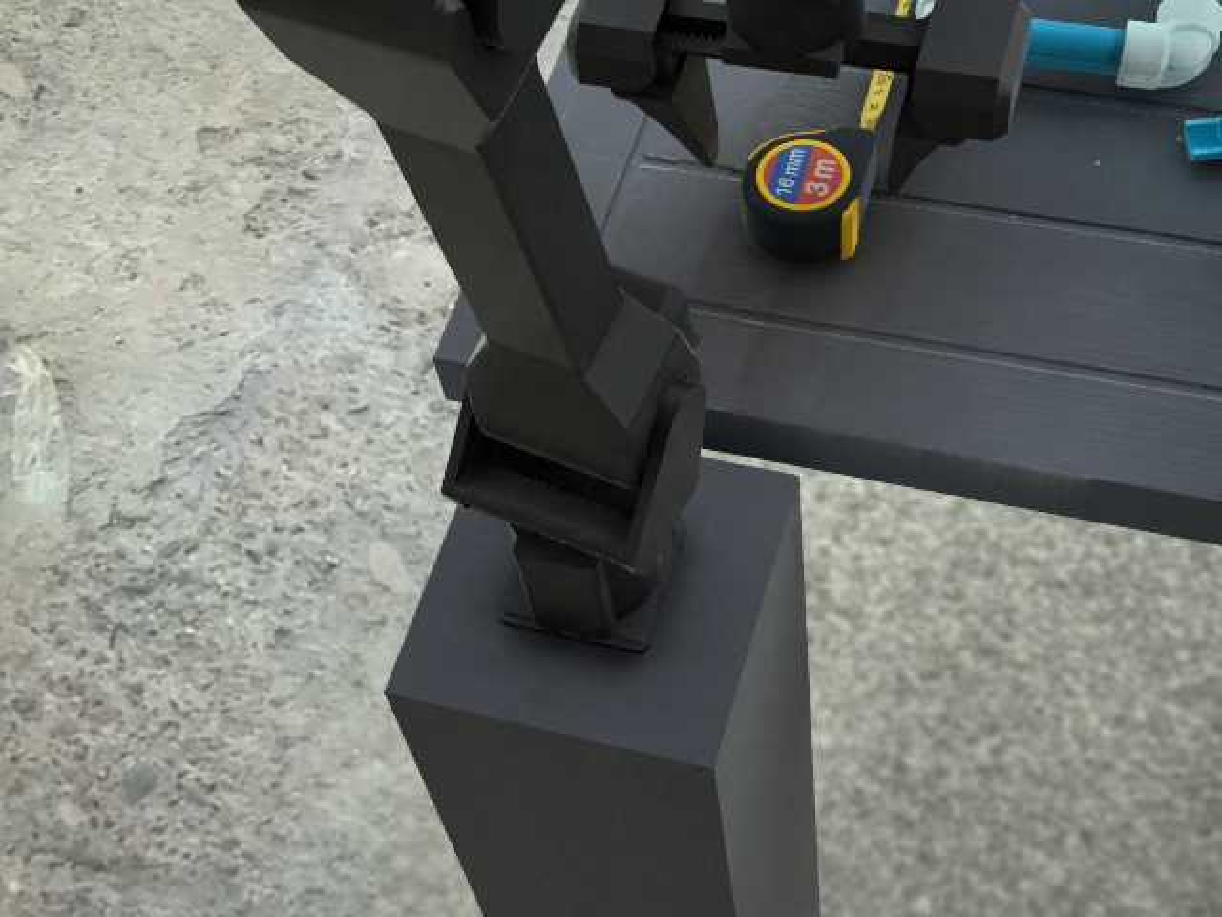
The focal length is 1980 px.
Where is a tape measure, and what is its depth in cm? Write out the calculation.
Pixel: (808, 186)
Edges: (754, 152), (874, 173)
Size in pixels = sqrt((874 - 754)^2 + (173 - 152)^2) = 122 px
Real size: about 5.7 cm
Depth = focal length * real size / size in pixels = 1980 * 5.7 / 122 = 92.5 cm
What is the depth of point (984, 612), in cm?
160.8
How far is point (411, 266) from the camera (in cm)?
183.3
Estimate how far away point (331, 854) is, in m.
1.52
